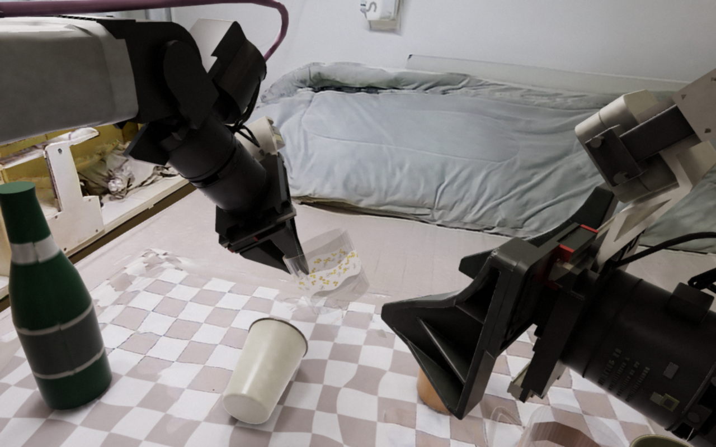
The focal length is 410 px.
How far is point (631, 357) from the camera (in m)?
0.175
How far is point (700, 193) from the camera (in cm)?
109.8
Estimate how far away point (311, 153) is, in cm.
117.0
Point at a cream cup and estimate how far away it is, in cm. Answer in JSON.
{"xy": [262, 393], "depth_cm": 45.1}
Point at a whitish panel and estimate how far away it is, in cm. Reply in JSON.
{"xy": [74, 218], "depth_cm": 79.9}
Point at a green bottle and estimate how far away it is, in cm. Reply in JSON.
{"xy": [42, 277], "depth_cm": 40.7}
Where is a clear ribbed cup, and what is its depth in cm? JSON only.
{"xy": [338, 273], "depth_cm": 39.9}
